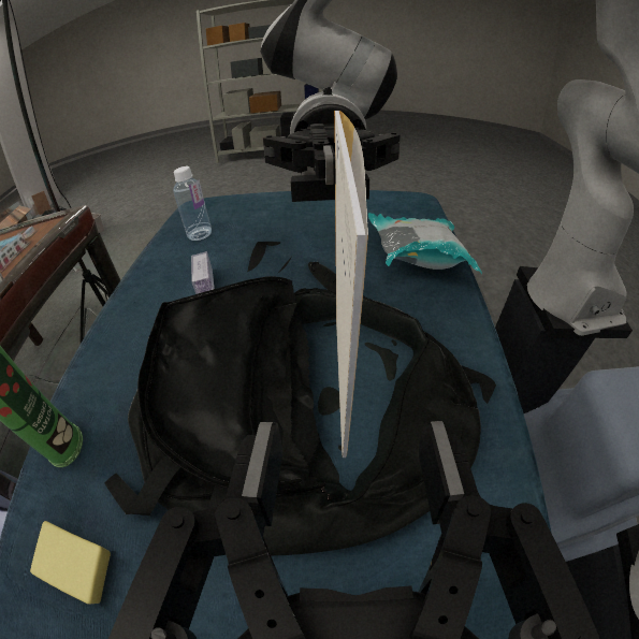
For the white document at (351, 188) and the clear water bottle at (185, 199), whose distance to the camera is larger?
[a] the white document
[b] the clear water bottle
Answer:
[b]
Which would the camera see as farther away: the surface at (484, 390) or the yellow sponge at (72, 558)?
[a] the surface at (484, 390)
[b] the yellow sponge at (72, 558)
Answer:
[a]
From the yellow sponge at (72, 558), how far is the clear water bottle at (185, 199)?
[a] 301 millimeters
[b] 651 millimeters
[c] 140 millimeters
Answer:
[b]
